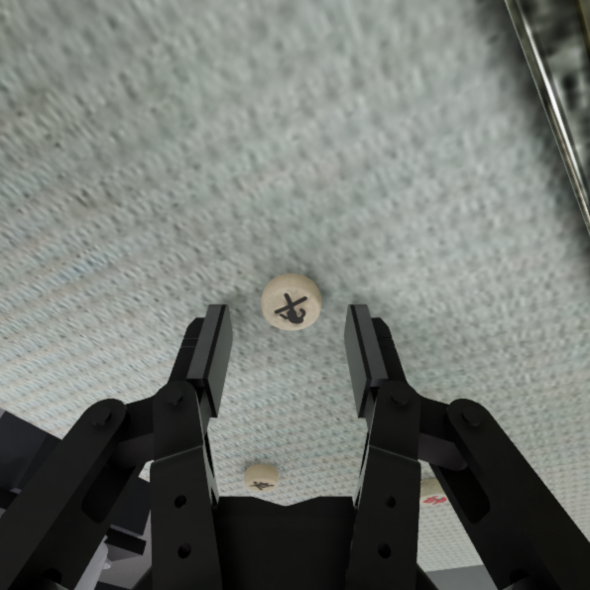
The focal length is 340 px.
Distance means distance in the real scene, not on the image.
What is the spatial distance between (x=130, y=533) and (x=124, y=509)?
27mm

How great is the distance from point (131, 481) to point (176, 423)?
28 mm

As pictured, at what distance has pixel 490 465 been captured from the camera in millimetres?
84

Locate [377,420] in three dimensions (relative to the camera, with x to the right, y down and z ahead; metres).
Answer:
(0.022, 0.034, 0.093)

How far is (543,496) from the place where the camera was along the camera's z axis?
0.079 metres

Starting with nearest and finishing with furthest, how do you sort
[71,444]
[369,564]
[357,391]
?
1. [369,564]
2. [71,444]
3. [357,391]

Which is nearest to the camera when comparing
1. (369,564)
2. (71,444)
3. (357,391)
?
(369,564)

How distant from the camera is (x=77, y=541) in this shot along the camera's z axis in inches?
3.24

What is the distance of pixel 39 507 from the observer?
0.249ft

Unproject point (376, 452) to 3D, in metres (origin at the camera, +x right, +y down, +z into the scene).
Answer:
(0.019, 0.037, 0.082)

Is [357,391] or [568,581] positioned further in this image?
[357,391]

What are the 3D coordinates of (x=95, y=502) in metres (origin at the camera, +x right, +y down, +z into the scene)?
(-0.055, 0.057, 0.094)

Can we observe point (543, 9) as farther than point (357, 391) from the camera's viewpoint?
No

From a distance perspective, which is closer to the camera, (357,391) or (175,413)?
(175,413)

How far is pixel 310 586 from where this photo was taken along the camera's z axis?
0.067 m

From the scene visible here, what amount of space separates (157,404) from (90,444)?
1.8 centimetres

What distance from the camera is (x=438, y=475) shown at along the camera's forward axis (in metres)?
0.103

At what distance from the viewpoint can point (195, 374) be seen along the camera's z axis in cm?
10.5

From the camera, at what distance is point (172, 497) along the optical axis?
2.88 inches

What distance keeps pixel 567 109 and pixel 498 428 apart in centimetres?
8.2

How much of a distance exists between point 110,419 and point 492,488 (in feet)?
0.319

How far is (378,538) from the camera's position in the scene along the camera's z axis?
0.068 meters
